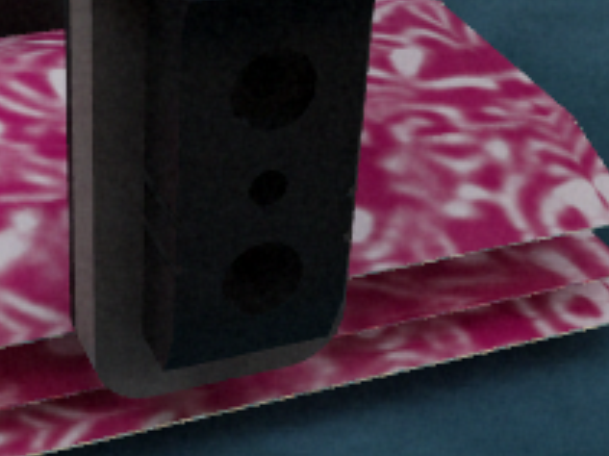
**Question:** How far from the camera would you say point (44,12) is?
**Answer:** 17.5 cm

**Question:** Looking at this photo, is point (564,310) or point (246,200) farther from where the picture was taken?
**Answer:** Point (564,310)

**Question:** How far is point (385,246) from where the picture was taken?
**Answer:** 14.3 cm

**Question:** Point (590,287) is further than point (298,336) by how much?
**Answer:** 3.1 cm

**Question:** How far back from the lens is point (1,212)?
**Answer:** 13.7 cm

